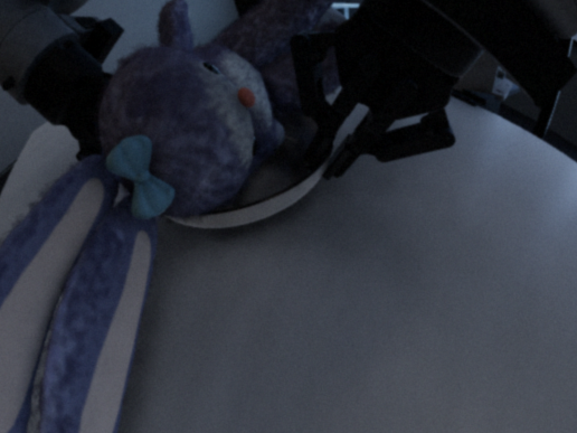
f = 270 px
The purple rabbit doll at pixel (155,152) is how far from the camera?
117 mm
Depth-wise, the spot at pixel (282,293) or the spot at pixel (272,88): which comes first?
The spot at pixel (282,293)
Compute the depth of the spot at pixel (387,351) in camera coordinates.
136 mm
